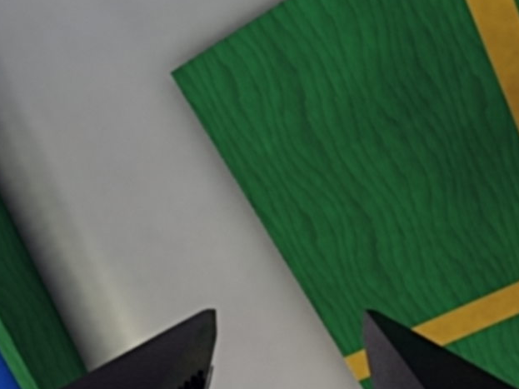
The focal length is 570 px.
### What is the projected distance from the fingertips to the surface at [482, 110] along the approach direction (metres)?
About 0.069 metres.

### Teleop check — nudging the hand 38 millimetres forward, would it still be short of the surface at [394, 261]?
yes

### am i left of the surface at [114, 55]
no

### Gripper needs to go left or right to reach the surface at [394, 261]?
Right.

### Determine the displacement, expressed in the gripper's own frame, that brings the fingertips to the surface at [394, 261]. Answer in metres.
You'd move 0.042 metres to the right, 0.012 metres down and 0.069 metres forward.

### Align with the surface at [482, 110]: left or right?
The surface at [482, 110]? right.

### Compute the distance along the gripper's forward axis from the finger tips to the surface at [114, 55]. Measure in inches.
About 3.9 inches.

